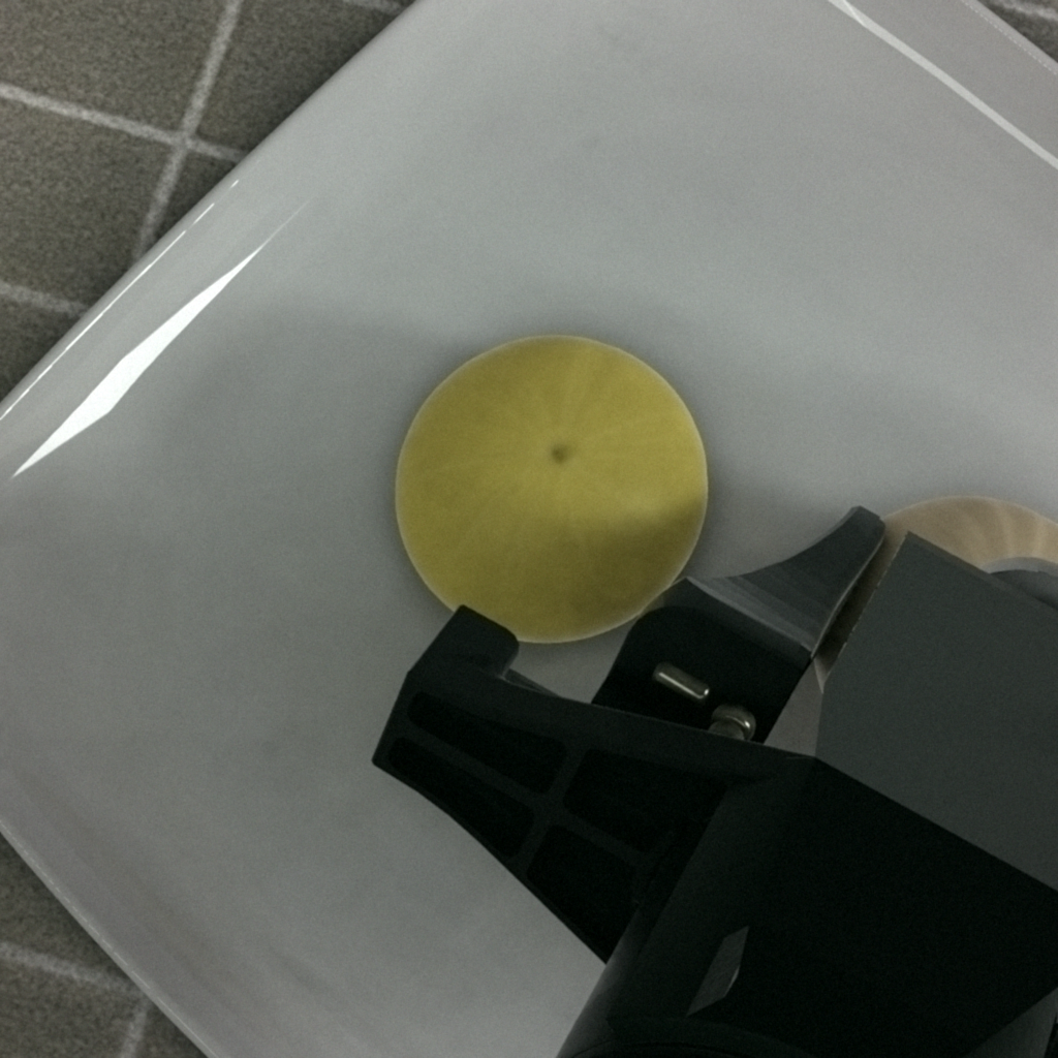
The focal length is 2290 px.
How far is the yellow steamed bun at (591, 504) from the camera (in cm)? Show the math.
Physical span ≈ 5.3 cm
Opposite edges: (412, 423), (692, 550)
Span in the image = √((692 - 412)² + (550 - 423)²) = 307 px
Distance from the camera = focal length × physical span / span in the image = 2290 × 5.3 / 307 = 39.5 cm
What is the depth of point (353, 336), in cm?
42.9
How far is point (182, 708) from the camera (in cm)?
40.8
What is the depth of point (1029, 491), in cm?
42.5
